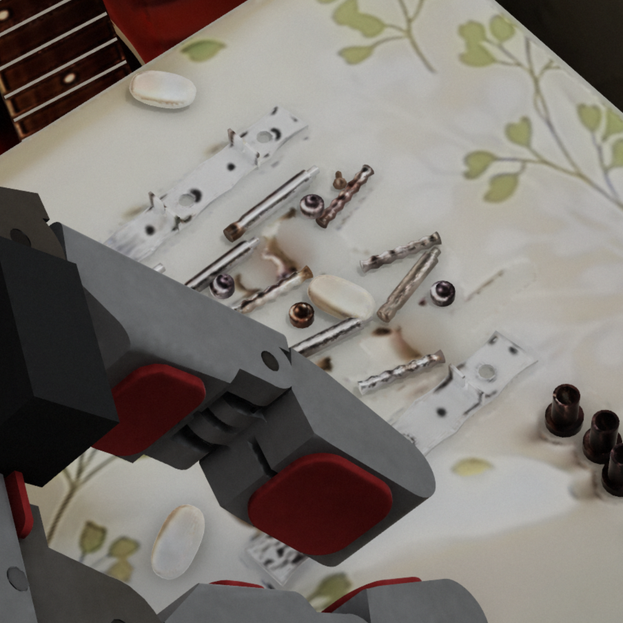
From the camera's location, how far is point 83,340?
44.6 centimetres

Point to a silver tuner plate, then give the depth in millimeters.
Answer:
(438, 418), 645 millimeters

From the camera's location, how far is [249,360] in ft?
1.77

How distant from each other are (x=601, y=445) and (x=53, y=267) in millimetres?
227

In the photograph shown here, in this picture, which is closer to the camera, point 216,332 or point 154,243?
point 216,332

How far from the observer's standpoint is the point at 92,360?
0.44 metres

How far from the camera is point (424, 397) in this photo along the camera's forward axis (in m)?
0.65

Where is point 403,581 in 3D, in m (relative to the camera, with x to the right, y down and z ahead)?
(0.022, 0.064, 0.535)

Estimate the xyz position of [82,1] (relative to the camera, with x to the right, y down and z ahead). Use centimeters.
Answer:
(-9.1, -12.2, 88.8)

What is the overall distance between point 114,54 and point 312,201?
0.853ft

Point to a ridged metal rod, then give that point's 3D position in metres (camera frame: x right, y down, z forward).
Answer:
(386, 376), at (0.022, 0.019, 0.651)

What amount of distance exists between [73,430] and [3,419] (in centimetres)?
1.5

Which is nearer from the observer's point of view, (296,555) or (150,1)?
(296,555)

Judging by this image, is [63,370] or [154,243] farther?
[154,243]

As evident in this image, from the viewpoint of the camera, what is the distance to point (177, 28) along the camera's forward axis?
3.273 ft

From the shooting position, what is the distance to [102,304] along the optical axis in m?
0.51

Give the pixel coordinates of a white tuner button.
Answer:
[181, 553]

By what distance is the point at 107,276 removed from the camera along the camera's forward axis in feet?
1.69

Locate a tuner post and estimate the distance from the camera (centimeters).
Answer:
(329, 336), 65.8 centimeters

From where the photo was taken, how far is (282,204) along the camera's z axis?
68.8cm

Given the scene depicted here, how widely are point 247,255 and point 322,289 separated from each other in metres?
0.03
